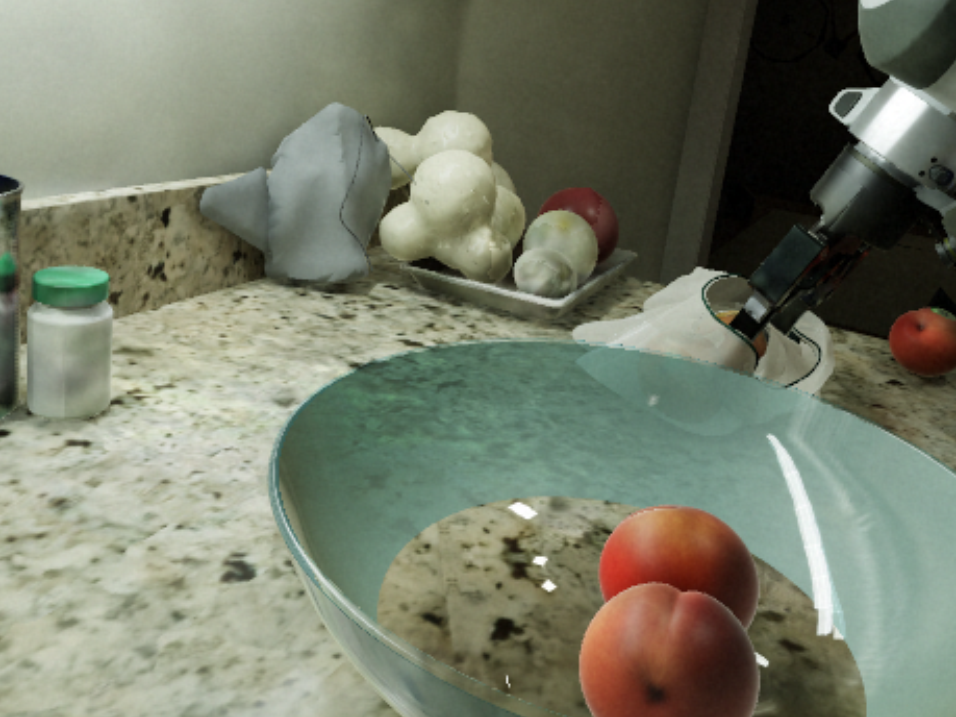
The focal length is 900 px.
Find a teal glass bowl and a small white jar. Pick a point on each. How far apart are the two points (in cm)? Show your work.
Teal glass bowl: at (440, 467), depth ≈ 45.1 cm
Small white jar: at (80, 380), depth ≈ 54.2 cm
Difference in the image plane ≈ 22.6 cm
Depth difference = 54.2 - 45.1 = 9.1 cm
Straight-line distance = √(difference in the image plane² + depth difference²) = √(22.6² + 9.1²) = 24.4 cm
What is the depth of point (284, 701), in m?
0.353
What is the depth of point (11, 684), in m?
0.343
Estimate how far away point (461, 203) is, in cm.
85.3
